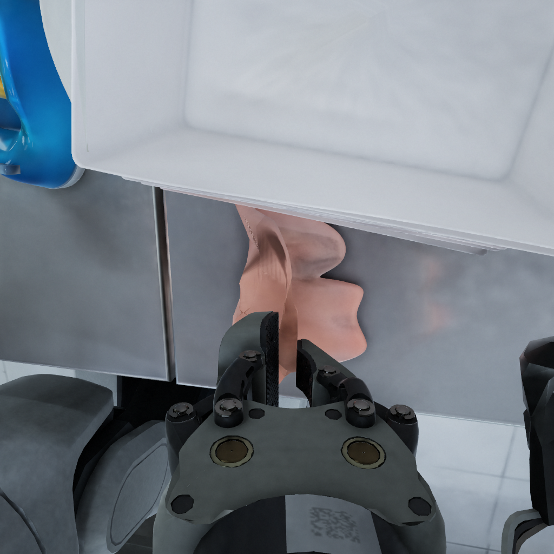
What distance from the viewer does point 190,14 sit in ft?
0.566

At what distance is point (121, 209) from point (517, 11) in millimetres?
256

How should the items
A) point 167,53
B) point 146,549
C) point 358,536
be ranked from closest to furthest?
point 358,536, point 167,53, point 146,549

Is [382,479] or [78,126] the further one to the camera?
[78,126]

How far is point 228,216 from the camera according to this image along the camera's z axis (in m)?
0.282

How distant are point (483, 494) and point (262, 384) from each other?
1.517m

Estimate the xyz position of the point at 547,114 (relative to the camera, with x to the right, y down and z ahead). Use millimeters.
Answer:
(104, -62, 154)

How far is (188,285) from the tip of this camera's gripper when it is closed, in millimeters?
117

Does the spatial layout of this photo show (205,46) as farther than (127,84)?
Yes

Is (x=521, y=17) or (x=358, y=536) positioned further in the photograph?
(x=521, y=17)

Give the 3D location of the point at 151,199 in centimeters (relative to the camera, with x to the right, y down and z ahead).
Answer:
(-9.0, -5.6, 28.9)

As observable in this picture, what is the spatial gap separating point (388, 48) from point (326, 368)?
134mm

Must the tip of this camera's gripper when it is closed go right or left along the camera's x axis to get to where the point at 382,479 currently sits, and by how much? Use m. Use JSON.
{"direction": "right", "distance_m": 0.023}

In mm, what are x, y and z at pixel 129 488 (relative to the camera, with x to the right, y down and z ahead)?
(-178, 254, 482)

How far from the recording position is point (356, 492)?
10.5 cm

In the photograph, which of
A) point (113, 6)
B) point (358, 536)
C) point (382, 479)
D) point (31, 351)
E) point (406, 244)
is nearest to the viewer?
point (358, 536)

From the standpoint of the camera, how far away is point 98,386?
1.717 ft

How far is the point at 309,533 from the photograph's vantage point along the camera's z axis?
8.2cm

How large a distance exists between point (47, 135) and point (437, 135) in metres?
0.226

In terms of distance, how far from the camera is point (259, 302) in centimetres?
24.5

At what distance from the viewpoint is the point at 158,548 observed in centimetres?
10.1

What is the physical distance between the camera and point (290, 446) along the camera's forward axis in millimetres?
121

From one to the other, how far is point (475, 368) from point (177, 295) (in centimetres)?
22.5

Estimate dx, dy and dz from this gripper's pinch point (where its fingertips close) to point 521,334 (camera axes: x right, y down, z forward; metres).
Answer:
(0.160, 0.000, 0.052)

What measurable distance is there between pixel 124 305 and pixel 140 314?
0.049ft

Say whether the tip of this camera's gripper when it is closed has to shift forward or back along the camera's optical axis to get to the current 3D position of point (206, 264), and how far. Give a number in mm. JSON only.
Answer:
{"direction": "forward", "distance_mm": 77}

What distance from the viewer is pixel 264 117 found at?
7.11 inches
